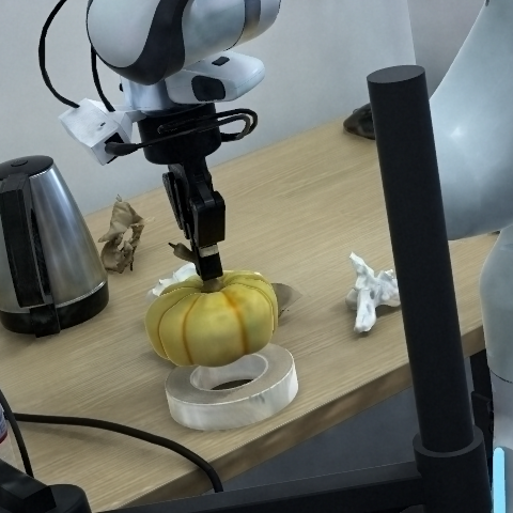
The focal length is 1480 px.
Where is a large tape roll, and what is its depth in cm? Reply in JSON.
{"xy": [228, 415], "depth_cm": 141.9}
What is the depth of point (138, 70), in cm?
120.7
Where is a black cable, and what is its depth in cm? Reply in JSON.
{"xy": [211, 472], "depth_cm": 135.6}
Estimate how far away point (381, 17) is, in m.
2.447
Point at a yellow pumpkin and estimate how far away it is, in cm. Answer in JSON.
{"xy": [189, 326], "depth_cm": 139.3}
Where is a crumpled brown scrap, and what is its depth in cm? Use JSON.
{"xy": [123, 213], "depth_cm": 187.5}
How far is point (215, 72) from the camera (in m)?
1.318
